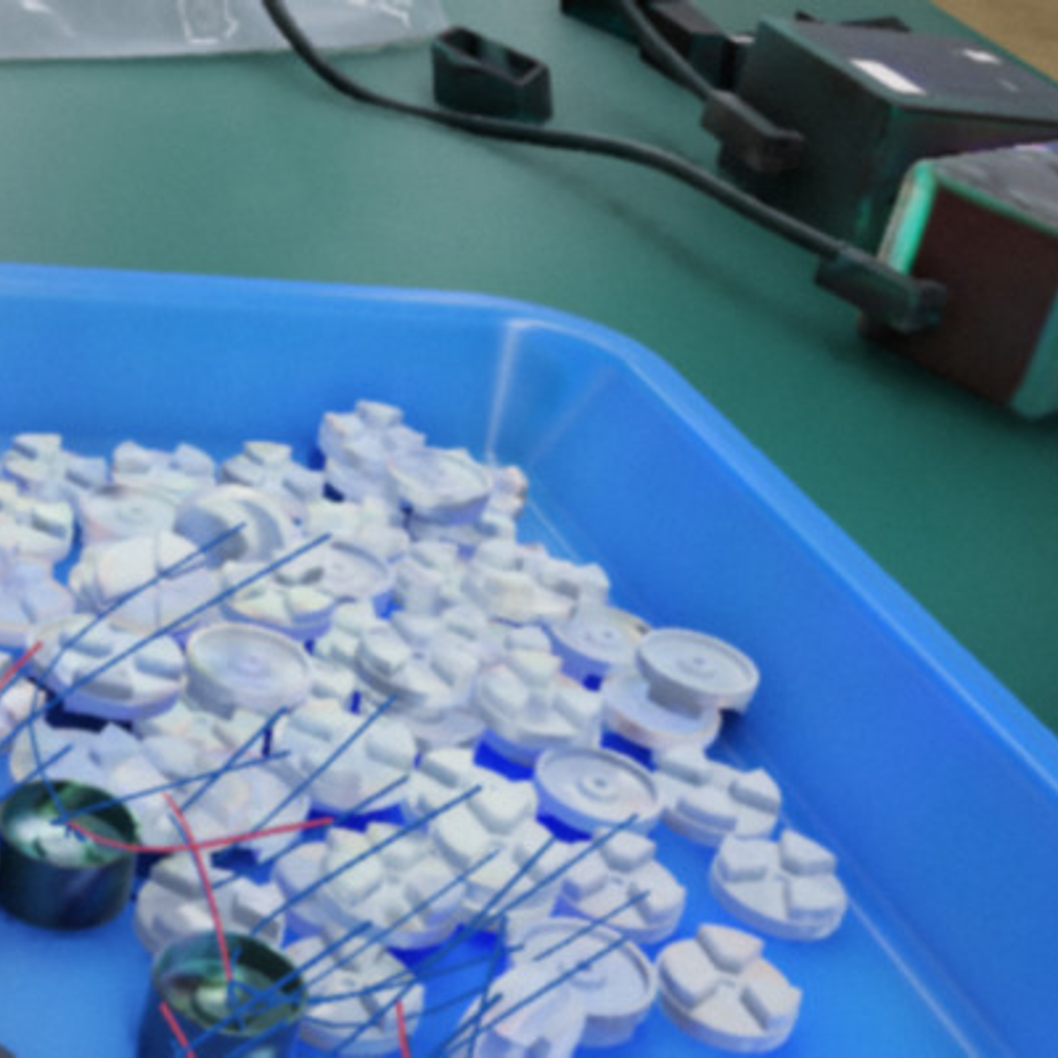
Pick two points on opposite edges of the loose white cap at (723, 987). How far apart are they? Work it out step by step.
Real size ≈ 2.0 cm
Edge pixels: (656, 958), (795, 1018)
Size in the image = √((795 - 656)² + (1018 - 958)²) = 151 px
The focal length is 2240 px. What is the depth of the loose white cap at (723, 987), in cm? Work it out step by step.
Depth = focal length × real size / size in the image = 2240 × 2.0 / 151 = 29.7 cm
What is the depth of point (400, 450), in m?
0.413
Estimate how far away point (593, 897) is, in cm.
31.7
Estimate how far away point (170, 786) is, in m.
0.294
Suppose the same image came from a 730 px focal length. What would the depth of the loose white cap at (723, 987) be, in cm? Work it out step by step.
Depth = focal length × real size / size in the image = 730 × 2.0 / 151 = 9.7 cm
